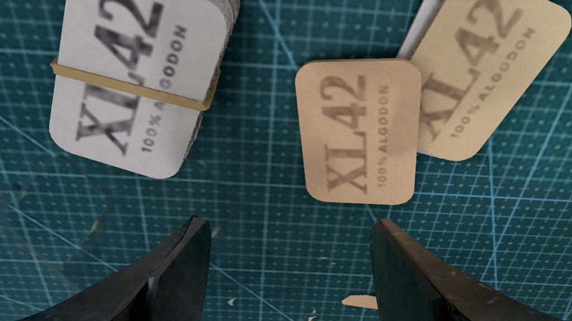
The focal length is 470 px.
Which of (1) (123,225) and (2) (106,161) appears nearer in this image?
(2) (106,161)

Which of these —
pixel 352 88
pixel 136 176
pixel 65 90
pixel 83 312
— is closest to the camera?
pixel 83 312

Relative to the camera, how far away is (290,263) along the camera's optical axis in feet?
0.683

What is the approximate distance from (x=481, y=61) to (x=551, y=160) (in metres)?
0.057

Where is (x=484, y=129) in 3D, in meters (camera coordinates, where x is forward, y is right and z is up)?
(0.161, 0.068, 0.011)

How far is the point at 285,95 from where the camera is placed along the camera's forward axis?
159 mm

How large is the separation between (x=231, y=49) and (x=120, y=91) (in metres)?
0.038

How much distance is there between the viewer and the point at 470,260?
20.7cm

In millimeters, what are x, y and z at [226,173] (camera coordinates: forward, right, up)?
(179, -23, -5)

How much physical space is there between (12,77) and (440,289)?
0.146 meters

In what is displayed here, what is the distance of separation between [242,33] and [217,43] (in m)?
0.027

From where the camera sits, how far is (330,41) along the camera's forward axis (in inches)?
5.82

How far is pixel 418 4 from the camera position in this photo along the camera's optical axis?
141 millimetres

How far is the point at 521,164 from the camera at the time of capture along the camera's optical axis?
0.176 metres

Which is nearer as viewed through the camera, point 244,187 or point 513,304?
point 513,304

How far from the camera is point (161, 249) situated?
11.4 centimetres

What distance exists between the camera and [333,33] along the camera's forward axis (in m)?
0.146
